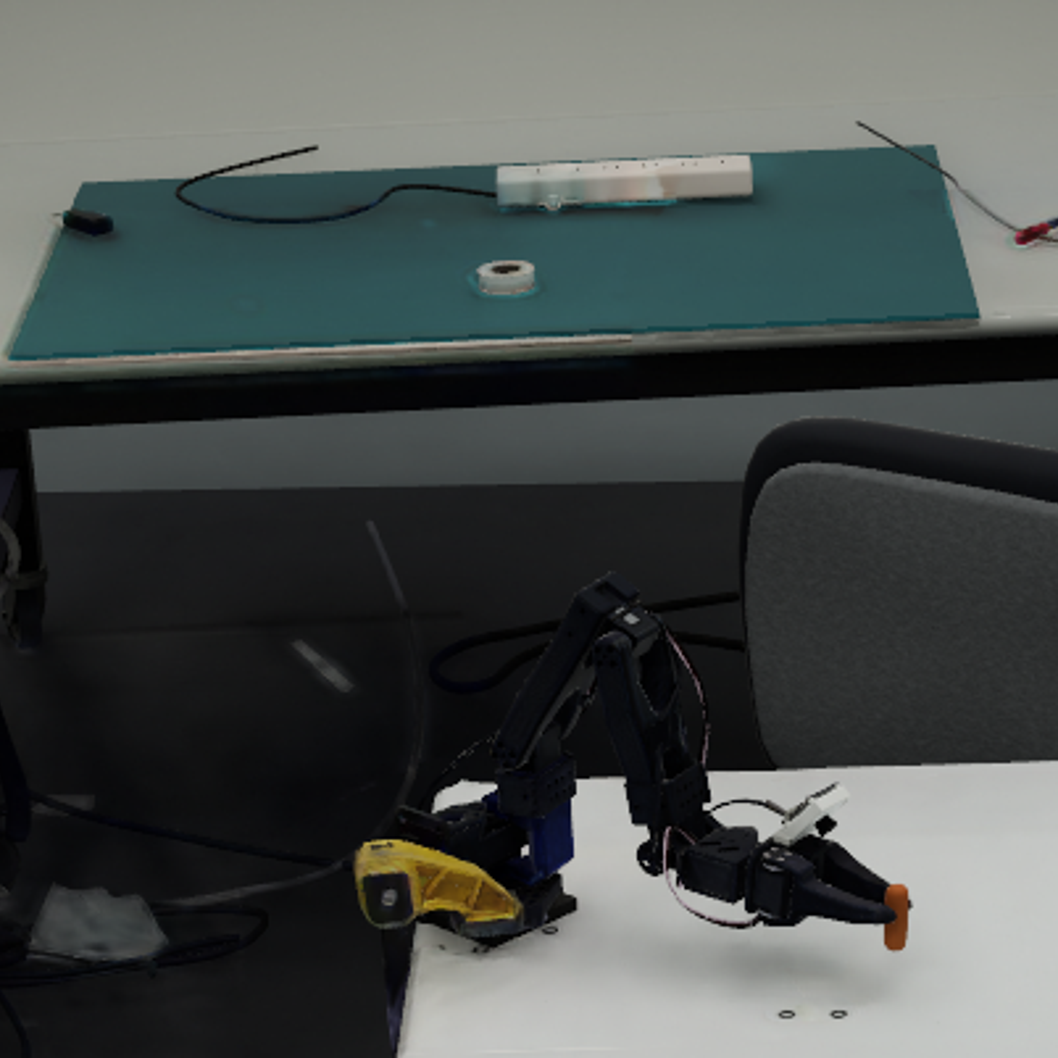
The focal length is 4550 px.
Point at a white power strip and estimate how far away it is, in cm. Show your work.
Position in the image: (527, 185)
Edge pixels: (497, 189), (752, 176)
Span in pixels = sqrt((752 - 497)^2 + (189 - 176)^2) = 255 px
True span: about 25.8 cm
Distance = focal length * true span / span in pixels = 4550 * 25.8 / 255 = 460.4 cm
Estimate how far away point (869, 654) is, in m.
3.988
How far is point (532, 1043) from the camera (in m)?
2.868
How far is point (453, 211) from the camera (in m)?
4.633
